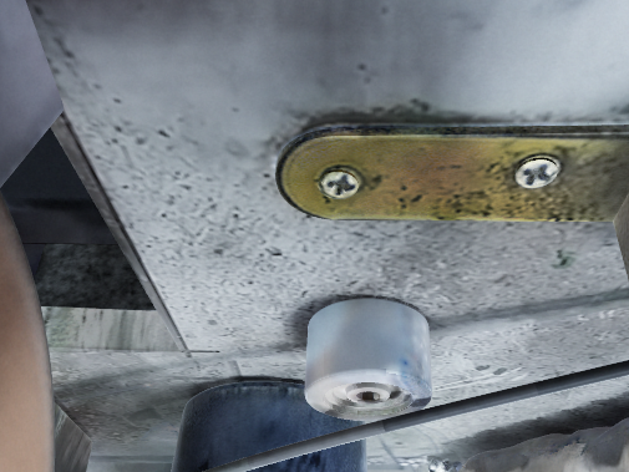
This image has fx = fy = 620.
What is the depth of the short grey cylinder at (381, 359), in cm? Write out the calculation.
Physical span ≈ 2.9 cm
Edges: (306, 359), (430, 359)
Span in the image = 430 − 306 = 124 px
Depth = focal length × physical span ÷ span in the image = 620 × 2.9 ÷ 124 = 14.5 cm
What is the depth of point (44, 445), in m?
0.129
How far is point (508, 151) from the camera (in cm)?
10.1
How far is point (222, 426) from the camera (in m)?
0.179
